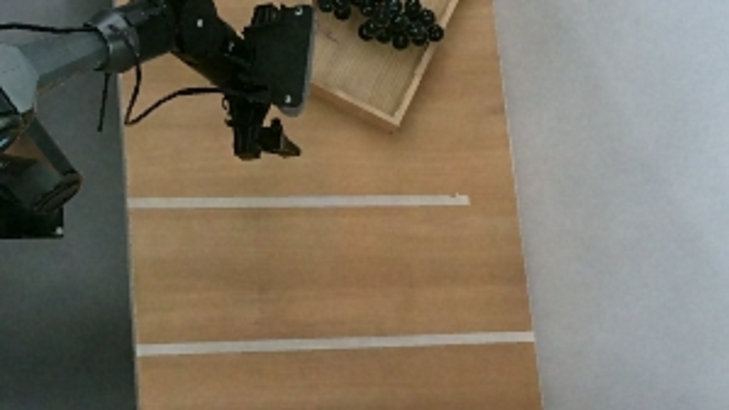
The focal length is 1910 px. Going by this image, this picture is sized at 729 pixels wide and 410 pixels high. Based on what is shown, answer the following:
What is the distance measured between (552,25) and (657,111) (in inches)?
12.13

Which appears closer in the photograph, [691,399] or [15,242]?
[691,399]

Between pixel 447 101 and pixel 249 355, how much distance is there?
38.9 centimetres

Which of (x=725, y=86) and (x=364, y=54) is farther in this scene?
(x=364, y=54)

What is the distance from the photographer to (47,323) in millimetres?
2767

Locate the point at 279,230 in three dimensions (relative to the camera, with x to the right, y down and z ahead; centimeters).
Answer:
(-9.4, 2.8, 210.1)

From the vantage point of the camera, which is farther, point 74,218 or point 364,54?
point 74,218

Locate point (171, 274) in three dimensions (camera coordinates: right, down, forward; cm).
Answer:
(-20.6, 7.4, 205.5)

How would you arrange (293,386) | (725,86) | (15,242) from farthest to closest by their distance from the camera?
(15,242), (293,386), (725,86)

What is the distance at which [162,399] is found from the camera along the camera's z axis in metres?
2.01

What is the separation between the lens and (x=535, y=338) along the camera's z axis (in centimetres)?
213.0

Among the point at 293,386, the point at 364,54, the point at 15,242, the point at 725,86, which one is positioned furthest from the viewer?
the point at 15,242

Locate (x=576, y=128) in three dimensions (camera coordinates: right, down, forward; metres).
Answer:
(0.222, -0.080, 1.991)

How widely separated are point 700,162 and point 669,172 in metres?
0.07

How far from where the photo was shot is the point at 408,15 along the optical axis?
2.17m

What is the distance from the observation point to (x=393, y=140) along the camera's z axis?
2.17m

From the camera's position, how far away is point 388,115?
7.059 ft

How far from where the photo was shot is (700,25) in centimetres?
168.0

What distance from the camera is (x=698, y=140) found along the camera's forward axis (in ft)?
5.55

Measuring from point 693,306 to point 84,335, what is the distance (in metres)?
1.28

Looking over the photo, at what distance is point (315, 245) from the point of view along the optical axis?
6.908 feet

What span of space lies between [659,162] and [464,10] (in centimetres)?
53.4

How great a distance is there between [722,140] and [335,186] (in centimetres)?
60.2
